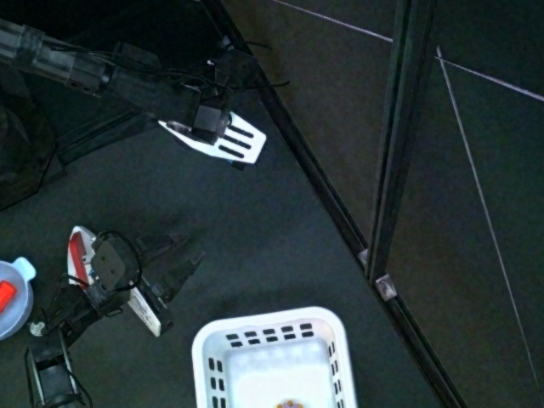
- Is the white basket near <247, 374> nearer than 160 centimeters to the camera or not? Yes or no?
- Yes.
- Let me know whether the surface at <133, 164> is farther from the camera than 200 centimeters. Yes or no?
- No.
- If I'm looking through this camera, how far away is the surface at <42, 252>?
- 111.6 centimeters.
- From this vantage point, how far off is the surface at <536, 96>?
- 35.2 centimeters.
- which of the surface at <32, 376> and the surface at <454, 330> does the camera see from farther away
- The surface at <32, 376>.
